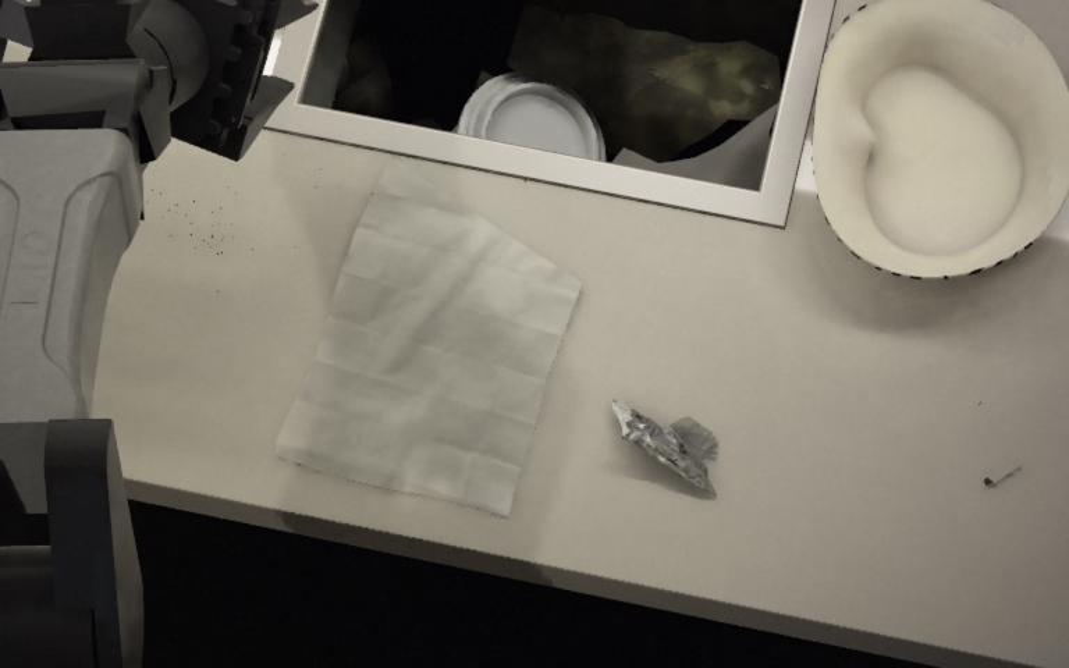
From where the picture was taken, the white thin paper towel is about 1.87 m away.
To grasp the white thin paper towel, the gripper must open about 0.12 m.
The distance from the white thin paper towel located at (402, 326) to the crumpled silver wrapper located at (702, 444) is 0.17 m.
